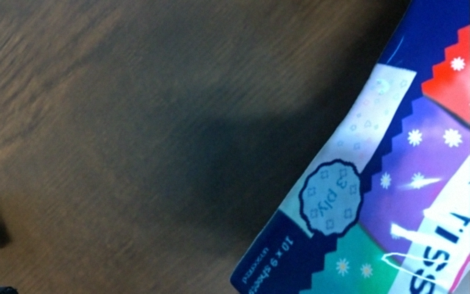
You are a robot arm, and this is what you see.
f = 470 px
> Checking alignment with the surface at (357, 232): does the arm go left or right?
Right.
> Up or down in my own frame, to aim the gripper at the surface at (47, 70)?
Down.
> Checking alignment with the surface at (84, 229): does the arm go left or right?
Left.
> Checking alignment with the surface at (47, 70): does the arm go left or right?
Left.
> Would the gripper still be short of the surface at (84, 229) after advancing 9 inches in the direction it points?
No.
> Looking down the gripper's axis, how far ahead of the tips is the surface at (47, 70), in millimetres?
248 millimetres.
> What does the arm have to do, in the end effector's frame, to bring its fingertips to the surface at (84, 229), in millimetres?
Left 108 millimetres / down 107 millimetres / forward 173 millimetres.
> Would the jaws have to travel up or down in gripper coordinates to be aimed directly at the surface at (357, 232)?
Down.
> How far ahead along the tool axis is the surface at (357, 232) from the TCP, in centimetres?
7.3 centimetres.
